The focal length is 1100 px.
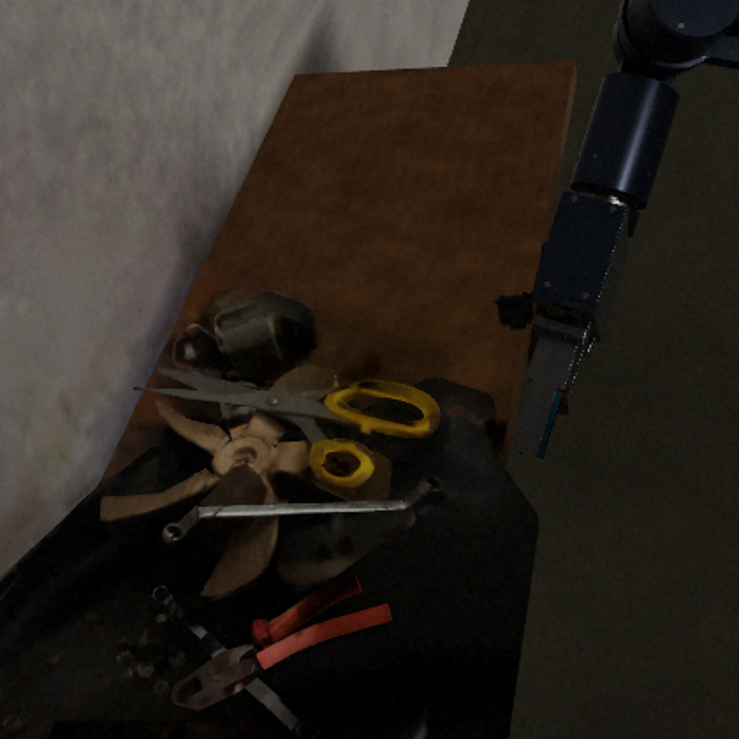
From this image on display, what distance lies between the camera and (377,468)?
958 mm

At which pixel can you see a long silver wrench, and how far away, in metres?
(423, 490), 0.938 metres

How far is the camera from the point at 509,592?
2.913ft

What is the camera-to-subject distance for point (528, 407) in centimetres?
74.5

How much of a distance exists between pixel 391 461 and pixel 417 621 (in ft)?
0.47

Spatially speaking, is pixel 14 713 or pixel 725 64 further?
pixel 14 713

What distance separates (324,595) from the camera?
90.1 cm

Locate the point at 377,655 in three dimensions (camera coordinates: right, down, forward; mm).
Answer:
(7, 224, 872)

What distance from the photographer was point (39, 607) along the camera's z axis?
0.95 meters

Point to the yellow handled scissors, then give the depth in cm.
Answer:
[273, 400], 100.6 cm

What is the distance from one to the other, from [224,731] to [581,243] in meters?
0.46

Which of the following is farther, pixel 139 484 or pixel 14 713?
pixel 139 484

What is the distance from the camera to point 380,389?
3.258 ft

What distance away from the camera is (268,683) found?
2.876 ft

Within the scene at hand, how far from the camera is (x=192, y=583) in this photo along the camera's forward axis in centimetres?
95.9

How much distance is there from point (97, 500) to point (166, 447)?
0.258 ft

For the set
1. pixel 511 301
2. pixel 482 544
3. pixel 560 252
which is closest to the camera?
pixel 560 252

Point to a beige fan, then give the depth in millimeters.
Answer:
[282, 456], 978 millimeters

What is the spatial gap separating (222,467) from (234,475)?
22mm

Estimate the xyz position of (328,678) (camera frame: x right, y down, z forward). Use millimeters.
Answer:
(-32, 240, 868)
